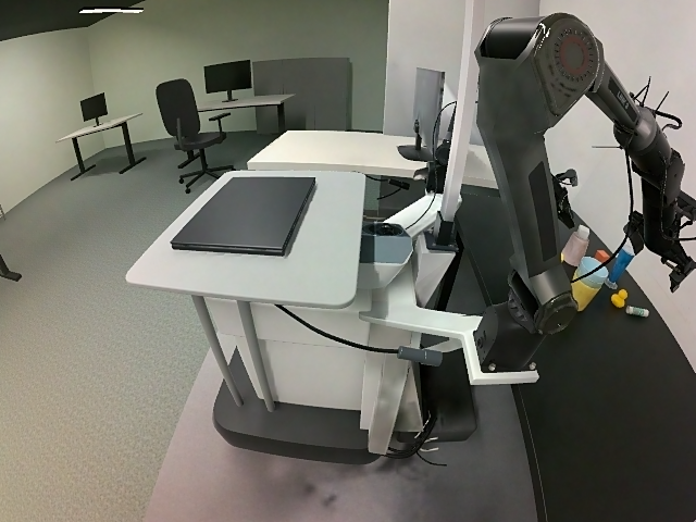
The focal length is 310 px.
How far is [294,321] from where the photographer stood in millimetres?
630

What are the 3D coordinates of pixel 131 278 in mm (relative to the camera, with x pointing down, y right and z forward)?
(32, -384, 451)

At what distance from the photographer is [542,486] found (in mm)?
302

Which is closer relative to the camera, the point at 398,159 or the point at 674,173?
the point at 674,173

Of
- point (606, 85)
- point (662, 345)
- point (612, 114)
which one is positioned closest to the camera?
point (606, 85)

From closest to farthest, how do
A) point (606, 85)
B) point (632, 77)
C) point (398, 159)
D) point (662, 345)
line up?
point (606, 85) → point (662, 345) → point (632, 77) → point (398, 159)

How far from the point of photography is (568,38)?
0.427ft

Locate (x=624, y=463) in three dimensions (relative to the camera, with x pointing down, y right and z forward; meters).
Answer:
(0.346, 0.472, 0.288)

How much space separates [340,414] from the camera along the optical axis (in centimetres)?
89.0

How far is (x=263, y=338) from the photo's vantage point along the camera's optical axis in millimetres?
677

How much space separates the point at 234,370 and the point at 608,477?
1.101 meters

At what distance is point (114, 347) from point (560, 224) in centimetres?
208.3

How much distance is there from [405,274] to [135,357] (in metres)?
1.343

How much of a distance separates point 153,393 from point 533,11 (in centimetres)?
264.0

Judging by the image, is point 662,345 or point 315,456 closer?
point 662,345

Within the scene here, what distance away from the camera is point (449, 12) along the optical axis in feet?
3.752

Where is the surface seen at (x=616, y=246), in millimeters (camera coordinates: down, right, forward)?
(-51, 934, 787)

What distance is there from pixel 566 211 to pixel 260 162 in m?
1.117

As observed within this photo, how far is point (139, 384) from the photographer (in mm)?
1087

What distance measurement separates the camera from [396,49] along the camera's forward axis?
1.304 m

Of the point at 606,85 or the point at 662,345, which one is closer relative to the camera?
the point at 606,85

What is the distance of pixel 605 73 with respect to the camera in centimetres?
16.1

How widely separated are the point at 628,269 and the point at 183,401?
1734 mm
